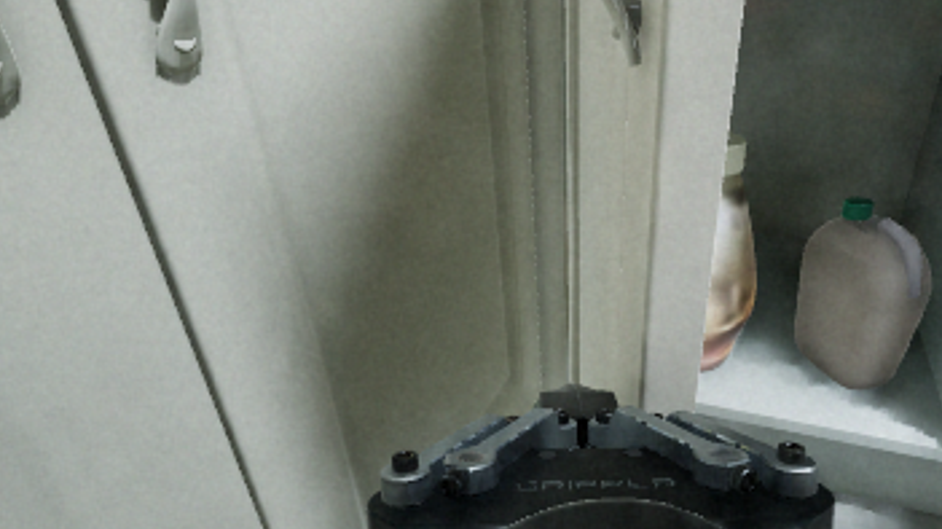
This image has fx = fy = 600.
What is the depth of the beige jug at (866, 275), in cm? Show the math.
Real size ≈ 17.6 cm
Opposite edges: (823, 370), (891, 220)
Apparent size = sqrt((891 - 823)^2 + (370 - 220)^2) = 165 px
Distance = focal length * real size / apparent size = 600 * 17.6 / 165 = 64.0 cm
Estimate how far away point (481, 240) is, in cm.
48.3
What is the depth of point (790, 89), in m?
0.910
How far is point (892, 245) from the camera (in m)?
0.573
